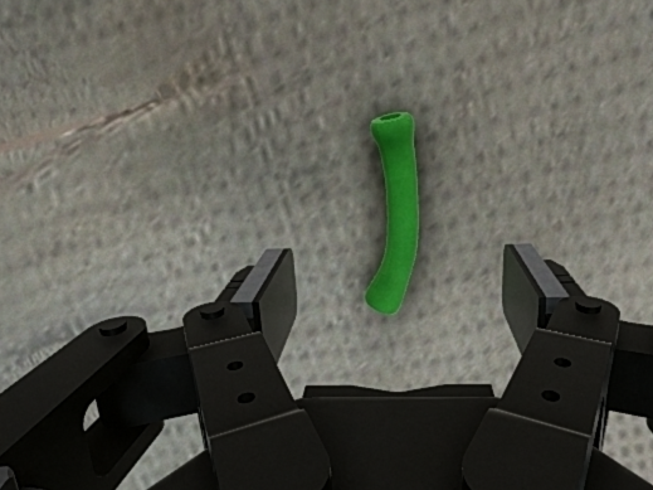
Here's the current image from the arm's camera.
To be in line with the green tube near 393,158, the fingertips should slide 2mm to the left.
Along the gripper's pointing direction, the green tube lies ahead of the fingertips by 51mm.
Along the gripper's pointing direction, pixel 24,289 lies ahead of the fingertips by 63mm.
According to the wrist camera, pixel 24,289 sits relative to the claw's center line at 36mm down.
Taken left-right from the claw, pixel 652,92 is located 95mm to the right.
The approach-axis offset between the TCP and pixel 652,92 is 65mm.
